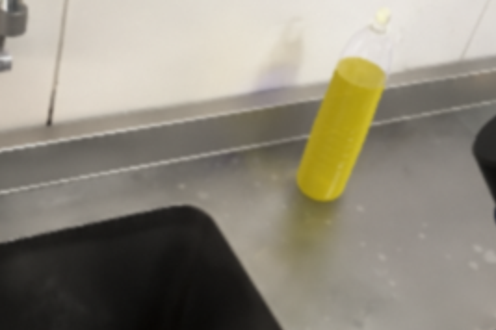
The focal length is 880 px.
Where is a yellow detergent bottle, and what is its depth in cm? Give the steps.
Pixel: (322, 149)
Edge pixels: (321, 105), (369, 123)
Apparent span = sqrt((369 - 321)^2 + (123 - 105)^2) = 51 px
Real span: about 5.4 cm
Depth = focal length * real span / apparent span = 880 * 5.4 / 51 = 93.2 cm
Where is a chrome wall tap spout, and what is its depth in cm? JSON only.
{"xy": [10, 6], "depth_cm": 54.0}
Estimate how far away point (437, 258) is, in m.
0.968
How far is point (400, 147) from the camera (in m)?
1.118
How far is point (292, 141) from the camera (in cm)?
108.1
